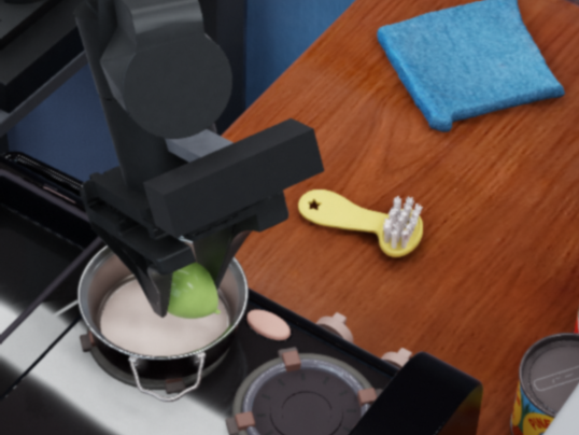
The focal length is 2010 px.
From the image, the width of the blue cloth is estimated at 0.4 ft.
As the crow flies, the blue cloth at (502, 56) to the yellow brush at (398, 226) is 0.7 ft.
